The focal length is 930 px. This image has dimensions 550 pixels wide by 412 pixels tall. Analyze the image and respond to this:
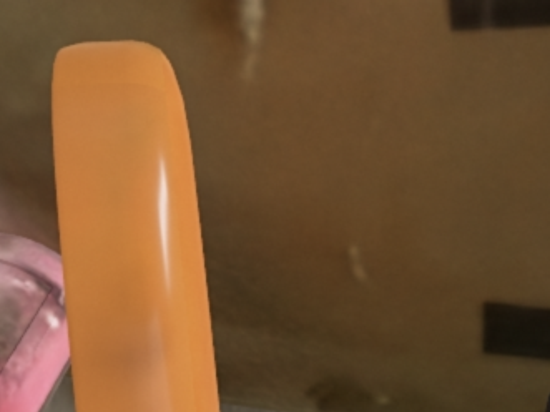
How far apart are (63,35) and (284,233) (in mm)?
129

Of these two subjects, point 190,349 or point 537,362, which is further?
point 537,362

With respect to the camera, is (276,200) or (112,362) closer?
(112,362)

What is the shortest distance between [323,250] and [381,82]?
88mm

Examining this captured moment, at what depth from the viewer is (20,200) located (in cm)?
47.4

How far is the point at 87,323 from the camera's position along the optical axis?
13.4 centimetres

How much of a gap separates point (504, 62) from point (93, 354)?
0.24 meters

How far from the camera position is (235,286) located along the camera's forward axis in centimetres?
44.2

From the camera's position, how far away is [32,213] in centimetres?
47.6

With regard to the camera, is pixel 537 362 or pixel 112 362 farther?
pixel 537 362

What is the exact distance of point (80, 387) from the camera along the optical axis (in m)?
0.13

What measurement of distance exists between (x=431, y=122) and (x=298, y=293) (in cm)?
11.4

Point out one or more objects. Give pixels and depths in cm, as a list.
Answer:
- orange slab (110, 318): 13.4 cm

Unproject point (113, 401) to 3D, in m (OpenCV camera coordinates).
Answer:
(-0.024, 0.029, 0.135)

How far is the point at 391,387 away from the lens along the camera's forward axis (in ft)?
1.49

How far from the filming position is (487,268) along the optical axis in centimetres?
38.9

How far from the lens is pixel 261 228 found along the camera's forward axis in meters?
0.41

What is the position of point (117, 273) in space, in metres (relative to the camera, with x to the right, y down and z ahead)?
(-0.023, 0.010, 0.135)
